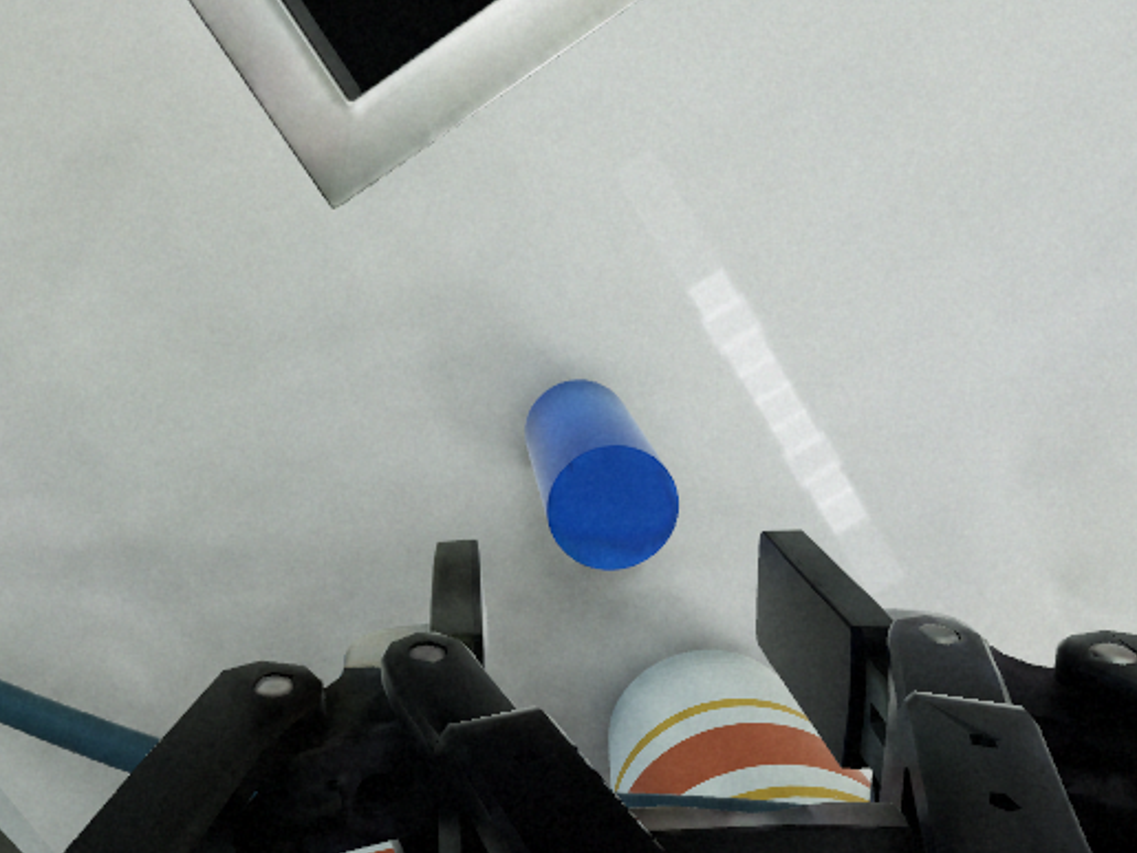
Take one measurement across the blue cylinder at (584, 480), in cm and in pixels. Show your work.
Real size ≈ 2.8 cm
Opposite edges: (542, 502), (651, 447)
Apparent size = √((651 − 542)² + (502 − 447)²) = 122 px
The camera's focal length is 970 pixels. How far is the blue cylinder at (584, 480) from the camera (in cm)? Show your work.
Distance from the camera = focal length × real size / apparent size = 970 × 2.8 / 122 = 22.3 cm
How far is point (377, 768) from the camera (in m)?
0.12
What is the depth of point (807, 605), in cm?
14.4
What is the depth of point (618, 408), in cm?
24.5
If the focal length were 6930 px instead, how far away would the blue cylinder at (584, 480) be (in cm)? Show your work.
Distance from the camera = focal length × real size / apparent size = 6930 × 2.8 / 122 = 159.0 cm
